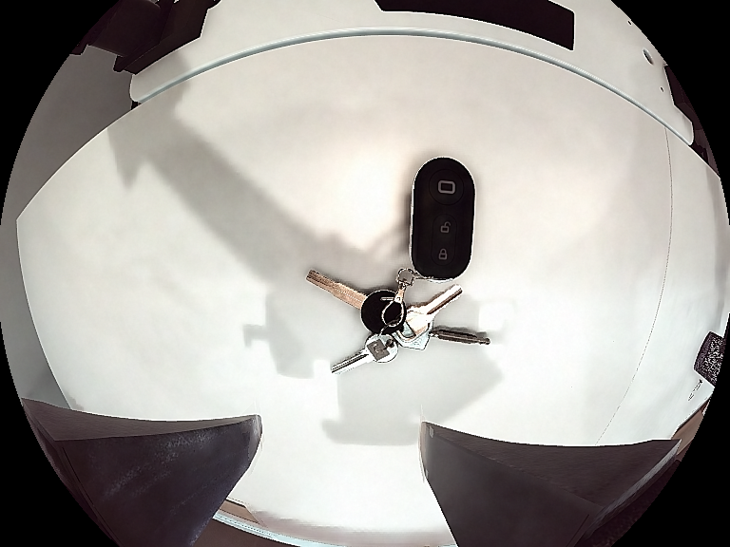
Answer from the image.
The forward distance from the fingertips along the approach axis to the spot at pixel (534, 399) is 8.7 cm.
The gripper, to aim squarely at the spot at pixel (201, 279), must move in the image up.
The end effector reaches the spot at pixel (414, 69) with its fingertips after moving 4.1 cm right, 18.6 cm up and 2.9 cm forward.
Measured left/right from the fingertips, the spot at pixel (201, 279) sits 11.3 cm left.
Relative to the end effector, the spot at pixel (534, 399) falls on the right.
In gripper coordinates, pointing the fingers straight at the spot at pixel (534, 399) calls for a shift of 15.6 cm right and 4.6 cm down.
